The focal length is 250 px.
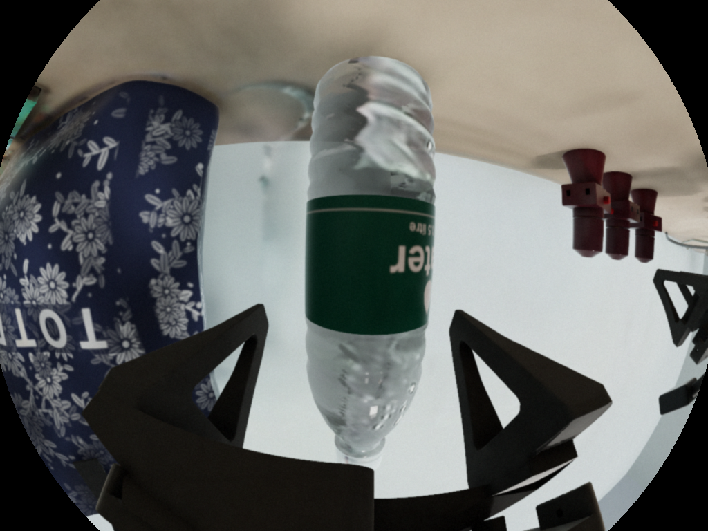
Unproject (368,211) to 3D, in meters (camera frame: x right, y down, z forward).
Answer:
(0.005, -0.019, 0.089)

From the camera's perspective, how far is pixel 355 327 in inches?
3.70

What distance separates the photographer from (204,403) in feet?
0.392

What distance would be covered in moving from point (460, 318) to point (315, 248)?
6.8cm

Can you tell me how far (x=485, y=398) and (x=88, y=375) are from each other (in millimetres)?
194

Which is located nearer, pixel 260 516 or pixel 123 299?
pixel 260 516

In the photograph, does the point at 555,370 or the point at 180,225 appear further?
the point at 180,225

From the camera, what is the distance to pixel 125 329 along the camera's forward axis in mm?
88

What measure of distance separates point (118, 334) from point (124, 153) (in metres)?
0.089

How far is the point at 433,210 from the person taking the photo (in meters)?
0.103

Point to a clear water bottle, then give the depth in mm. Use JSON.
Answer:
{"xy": [382, 164], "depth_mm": 88}

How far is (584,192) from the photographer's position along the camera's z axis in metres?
0.131

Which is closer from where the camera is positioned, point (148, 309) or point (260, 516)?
point (260, 516)

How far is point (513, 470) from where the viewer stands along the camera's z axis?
0.152 ft

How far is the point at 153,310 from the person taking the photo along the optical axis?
10.1cm

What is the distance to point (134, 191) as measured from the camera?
87 millimetres

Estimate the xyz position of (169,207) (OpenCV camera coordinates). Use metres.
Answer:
(-0.096, -0.031, 0.106)
